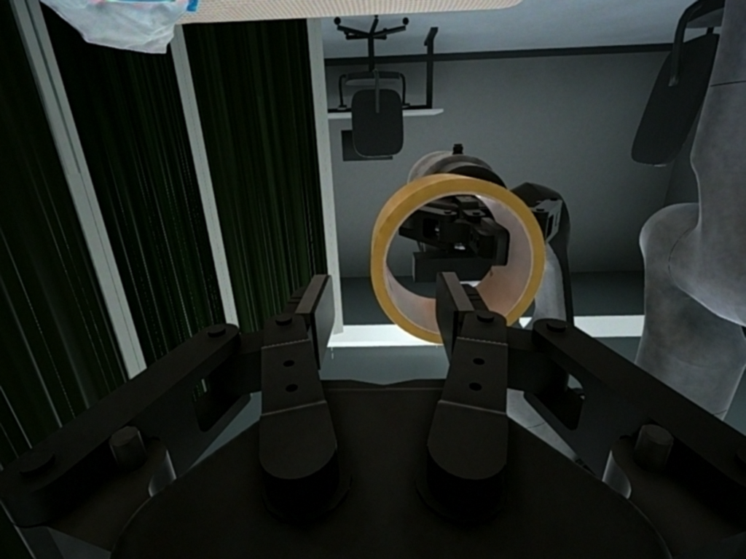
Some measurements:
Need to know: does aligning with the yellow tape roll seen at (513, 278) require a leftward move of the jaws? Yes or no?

no

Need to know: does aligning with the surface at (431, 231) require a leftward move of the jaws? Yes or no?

no

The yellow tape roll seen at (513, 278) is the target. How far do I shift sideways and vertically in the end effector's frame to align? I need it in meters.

Move the gripper 0.071 m right and 0.012 m down.

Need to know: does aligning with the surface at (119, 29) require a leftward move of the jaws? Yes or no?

yes

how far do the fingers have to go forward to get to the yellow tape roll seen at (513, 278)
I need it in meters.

It's 0.054 m.

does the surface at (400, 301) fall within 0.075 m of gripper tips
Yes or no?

yes

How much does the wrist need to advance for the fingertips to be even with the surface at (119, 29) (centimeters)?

Approx. 26.6 cm.

